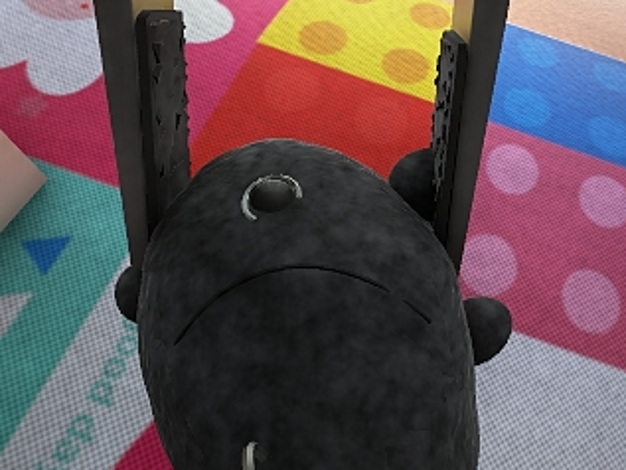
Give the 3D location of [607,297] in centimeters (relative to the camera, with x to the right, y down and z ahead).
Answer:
(11.5, 2.5, 19.8)

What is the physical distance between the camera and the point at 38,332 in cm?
20.6

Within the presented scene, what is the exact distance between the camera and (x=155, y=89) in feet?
0.364

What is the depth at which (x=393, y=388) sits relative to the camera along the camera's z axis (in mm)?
97

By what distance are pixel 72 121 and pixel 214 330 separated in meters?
0.166

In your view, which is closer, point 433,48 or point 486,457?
point 486,457

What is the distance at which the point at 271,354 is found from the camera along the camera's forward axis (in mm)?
99

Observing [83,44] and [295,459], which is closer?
[295,459]

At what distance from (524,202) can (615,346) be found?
2.53 inches

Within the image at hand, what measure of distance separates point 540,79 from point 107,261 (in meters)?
0.203

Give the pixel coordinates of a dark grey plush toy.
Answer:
(311,279)

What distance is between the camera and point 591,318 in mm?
195

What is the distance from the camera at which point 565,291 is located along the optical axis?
20.0 cm

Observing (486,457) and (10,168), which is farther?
(10,168)

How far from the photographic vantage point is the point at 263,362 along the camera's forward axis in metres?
0.099

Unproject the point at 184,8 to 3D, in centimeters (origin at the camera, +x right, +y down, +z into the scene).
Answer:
(-5.7, -10.7, 26.0)

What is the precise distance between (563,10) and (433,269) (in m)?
0.263

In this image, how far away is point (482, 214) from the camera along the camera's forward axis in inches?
8.40
